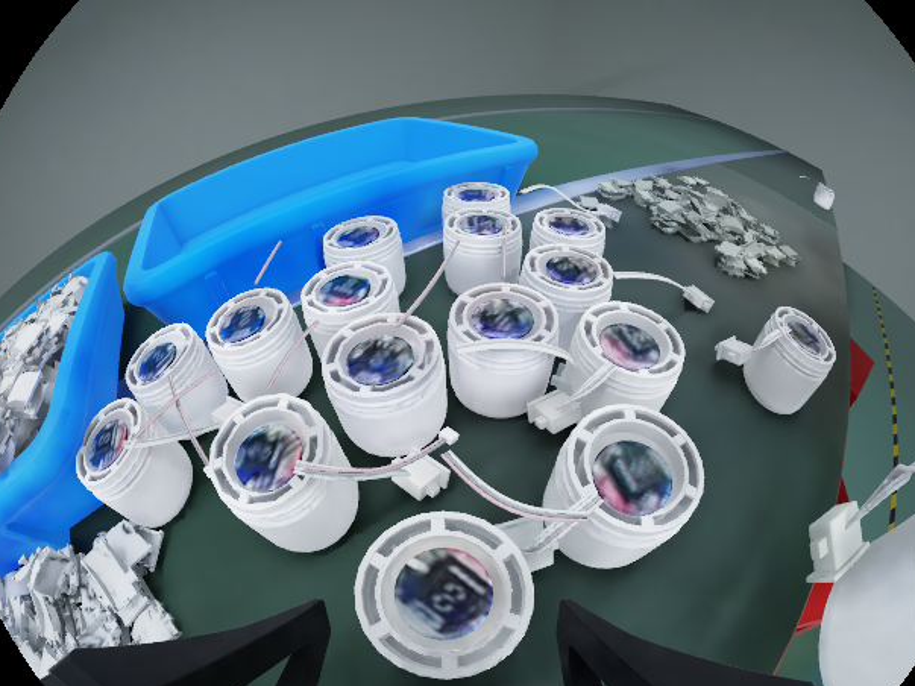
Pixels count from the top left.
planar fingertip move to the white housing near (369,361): 3 centimeters left, then 7 centimeters up.
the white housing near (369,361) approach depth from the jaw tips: 6 centimeters.
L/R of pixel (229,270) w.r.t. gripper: Left.
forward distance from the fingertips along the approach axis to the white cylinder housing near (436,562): 1 centimeter.
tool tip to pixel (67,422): 19 centimeters.
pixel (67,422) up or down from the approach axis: It's up.
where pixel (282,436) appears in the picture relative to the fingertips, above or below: Above.
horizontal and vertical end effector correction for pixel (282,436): 6 centimeters left, then 5 centimeters up.
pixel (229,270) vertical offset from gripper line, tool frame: 13 centimeters up.
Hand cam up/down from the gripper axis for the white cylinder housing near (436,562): Up.
